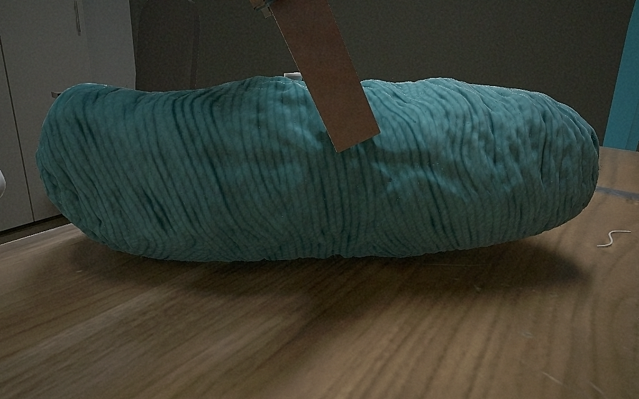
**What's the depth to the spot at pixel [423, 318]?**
Roughly 21.2 cm

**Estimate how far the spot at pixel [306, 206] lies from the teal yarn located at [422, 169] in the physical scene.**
Roughly 5.6 cm

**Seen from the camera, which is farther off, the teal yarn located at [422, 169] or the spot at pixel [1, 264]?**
The spot at pixel [1, 264]

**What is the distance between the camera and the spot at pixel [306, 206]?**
Roughly 21.0 cm

